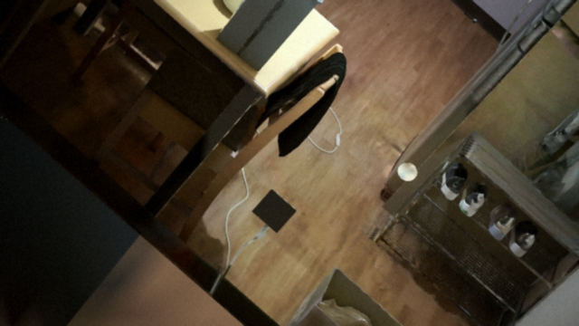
Which is more close to camera, the point at [87, 91] or the point at [335, 163]?
The point at [87, 91]
Give me the depth of the black cloth at [295, 90].
4.55 m
Say the depth of the point at [311, 115].
4.43 m
